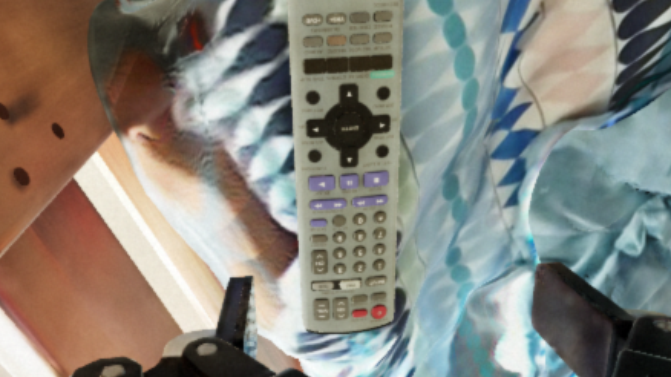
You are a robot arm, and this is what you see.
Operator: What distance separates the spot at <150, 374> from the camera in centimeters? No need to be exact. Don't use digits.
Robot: Eleven centimetres
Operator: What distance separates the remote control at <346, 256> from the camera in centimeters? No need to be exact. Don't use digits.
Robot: Twenty-seven centimetres
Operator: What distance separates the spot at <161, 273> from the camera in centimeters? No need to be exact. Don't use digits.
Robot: One hundred twenty centimetres
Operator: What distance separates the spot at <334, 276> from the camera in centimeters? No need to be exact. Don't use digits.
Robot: Twenty-eight centimetres
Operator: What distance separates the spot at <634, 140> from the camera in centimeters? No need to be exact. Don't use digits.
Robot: Thirty-nine centimetres
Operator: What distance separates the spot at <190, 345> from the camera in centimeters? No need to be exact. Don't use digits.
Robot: Eleven centimetres
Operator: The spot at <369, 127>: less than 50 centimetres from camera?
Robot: Yep
